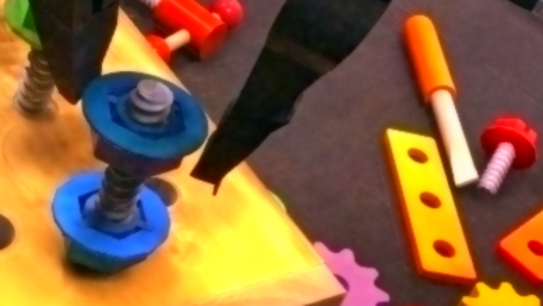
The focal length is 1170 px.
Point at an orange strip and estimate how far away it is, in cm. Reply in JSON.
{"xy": [439, 228], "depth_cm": 60.8}
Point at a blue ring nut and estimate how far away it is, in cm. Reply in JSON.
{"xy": [112, 148], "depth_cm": 30.6}
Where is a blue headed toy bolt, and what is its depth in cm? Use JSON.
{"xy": [109, 200], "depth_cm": 32.7}
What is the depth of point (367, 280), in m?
0.553
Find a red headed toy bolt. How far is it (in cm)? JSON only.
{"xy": [499, 137], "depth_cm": 66.6}
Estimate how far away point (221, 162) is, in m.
0.303
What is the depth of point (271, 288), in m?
0.355
